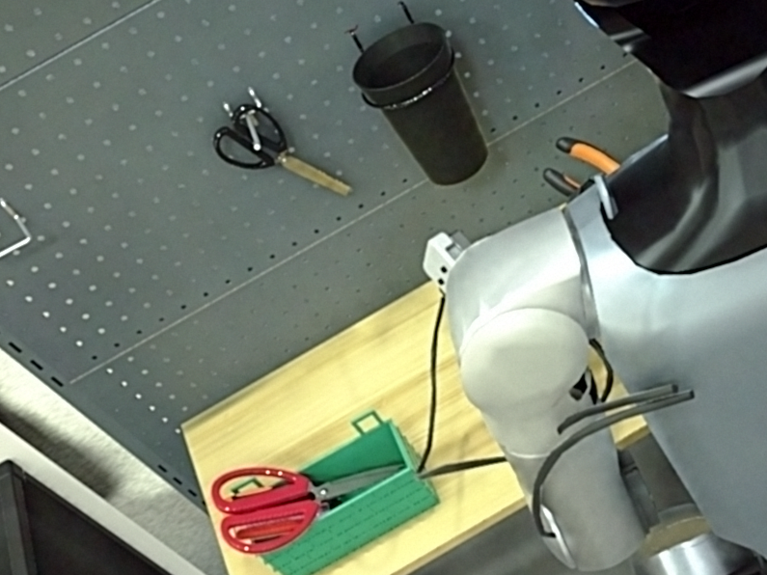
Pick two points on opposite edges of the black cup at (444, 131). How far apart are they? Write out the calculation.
Actual span ~ 6.5 cm
Edges: (409, 153), (474, 114)
Span in pixels = sqrt((474 - 409)**2 + (153 - 114)**2) = 76 px
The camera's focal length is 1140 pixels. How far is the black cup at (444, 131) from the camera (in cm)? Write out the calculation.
Distance from the camera = focal length * actual span / span in pixels = 1140 * 6.5 / 76 = 97.5 cm
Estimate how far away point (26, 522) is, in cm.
139.0
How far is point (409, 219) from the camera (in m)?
1.147
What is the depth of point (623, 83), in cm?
113.8
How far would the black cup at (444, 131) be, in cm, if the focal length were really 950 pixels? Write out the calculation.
Distance from the camera = focal length * actual span / span in pixels = 950 * 6.5 / 76 = 81.2 cm
